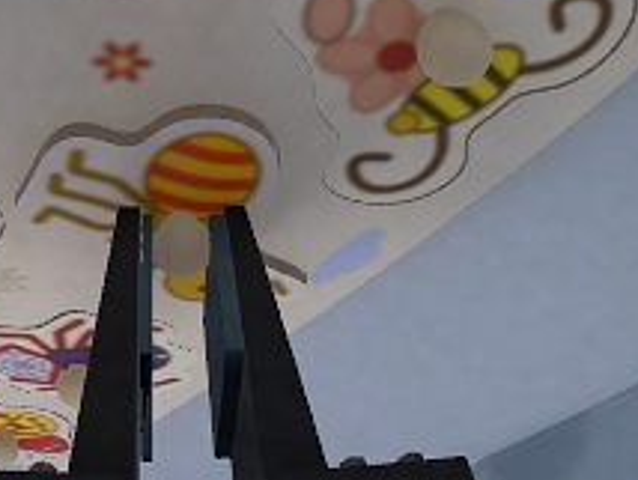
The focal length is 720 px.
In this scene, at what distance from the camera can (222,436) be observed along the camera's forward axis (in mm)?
121

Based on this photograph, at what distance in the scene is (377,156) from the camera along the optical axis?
0.139 meters

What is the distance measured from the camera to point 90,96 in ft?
0.377

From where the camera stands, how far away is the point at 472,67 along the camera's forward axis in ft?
0.346

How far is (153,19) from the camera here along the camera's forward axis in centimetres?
10.4

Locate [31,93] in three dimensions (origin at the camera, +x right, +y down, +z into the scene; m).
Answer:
(-0.048, -0.025, 0.112)

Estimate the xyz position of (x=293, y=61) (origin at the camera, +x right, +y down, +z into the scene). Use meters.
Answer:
(-0.004, -0.029, 0.116)

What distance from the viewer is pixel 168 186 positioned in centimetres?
13.3

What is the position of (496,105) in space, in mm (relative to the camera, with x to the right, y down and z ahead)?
(34, -25, 132)

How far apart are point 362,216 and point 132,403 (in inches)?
2.94

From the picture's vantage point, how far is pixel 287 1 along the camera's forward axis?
0.105 metres

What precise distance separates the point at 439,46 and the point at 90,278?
3.91 inches

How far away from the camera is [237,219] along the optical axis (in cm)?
13.6

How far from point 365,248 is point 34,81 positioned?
86mm

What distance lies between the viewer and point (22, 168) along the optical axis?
0.416ft
